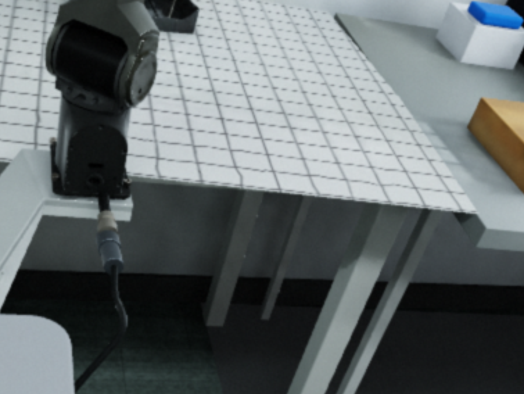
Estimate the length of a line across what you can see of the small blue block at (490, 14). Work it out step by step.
Physical size ~ 9.4 cm
Edge pixels: (467, 11), (522, 19)
Size in the image = sqrt((522 - 467)**2 + (19 - 11)**2) = 56 px
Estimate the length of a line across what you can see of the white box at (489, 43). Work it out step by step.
Physical size ~ 15.3 cm
Edge pixels: (441, 23), (519, 56)
Size in the image = sqrt((519 - 441)**2 + (56 - 23)**2) = 85 px
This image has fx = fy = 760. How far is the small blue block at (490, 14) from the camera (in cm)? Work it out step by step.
Depth = focal length * physical size / size in the image = 760 * 9.4 / 56 = 127.6 cm
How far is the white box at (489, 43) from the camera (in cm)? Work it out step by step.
Depth = focal length * physical size / size in the image = 760 * 15.3 / 85 = 136.8 cm
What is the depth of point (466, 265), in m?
1.98
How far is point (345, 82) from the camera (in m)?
1.19
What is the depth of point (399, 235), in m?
1.87
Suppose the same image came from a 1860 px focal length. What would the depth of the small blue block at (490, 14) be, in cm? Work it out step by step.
Depth = focal length * physical size / size in the image = 1860 * 9.4 / 56 = 312.2 cm
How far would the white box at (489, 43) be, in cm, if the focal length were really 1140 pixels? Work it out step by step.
Depth = focal length * physical size / size in the image = 1140 * 15.3 / 85 = 205.2 cm
